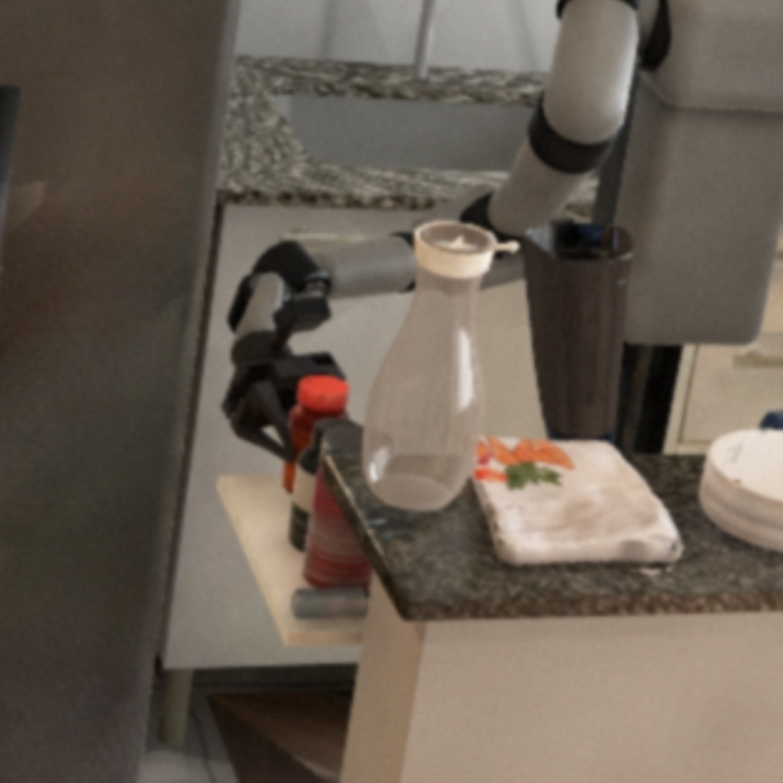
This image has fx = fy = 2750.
**Question:** Measure longest side of the clear bottle at column 428, row 413. (Unit: cm) No need to be exact.
**Answer:** 21

**Question:** Tell me how wide the clear bottle at column 428, row 413 is. (Unit: cm) No need to be exact.
**Answer:** 9

